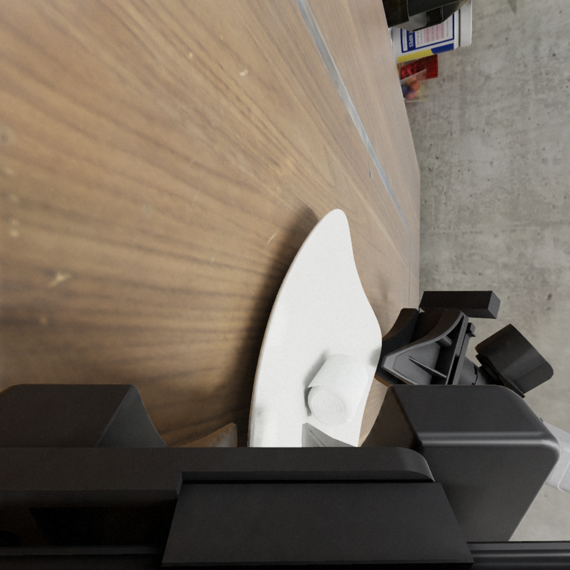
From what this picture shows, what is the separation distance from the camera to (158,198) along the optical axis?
0.13 meters

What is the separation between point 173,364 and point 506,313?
1003 mm

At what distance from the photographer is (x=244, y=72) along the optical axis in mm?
183

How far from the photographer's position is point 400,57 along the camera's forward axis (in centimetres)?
92.8

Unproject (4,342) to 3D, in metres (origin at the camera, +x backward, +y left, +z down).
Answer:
(-0.086, 0.070, 0.014)

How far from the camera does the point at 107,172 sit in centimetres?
11.1

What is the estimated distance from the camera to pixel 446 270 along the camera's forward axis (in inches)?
39.18

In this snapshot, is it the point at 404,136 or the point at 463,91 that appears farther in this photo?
the point at 463,91

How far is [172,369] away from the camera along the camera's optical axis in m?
0.14

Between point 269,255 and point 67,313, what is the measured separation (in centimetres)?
12.2

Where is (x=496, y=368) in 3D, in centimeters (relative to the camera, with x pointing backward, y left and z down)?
(-41.5, -25.4, 10.0)

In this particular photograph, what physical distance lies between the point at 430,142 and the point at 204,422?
3.797 feet

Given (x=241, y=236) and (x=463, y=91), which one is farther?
(x=463, y=91)

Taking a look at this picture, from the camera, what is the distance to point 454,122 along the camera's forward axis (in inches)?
41.34

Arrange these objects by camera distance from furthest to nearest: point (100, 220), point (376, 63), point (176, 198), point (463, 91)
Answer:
point (463, 91) → point (376, 63) → point (176, 198) → point (100, 220)

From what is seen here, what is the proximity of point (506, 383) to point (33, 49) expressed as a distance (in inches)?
19.51

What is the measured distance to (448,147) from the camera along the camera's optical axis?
41.20 inches
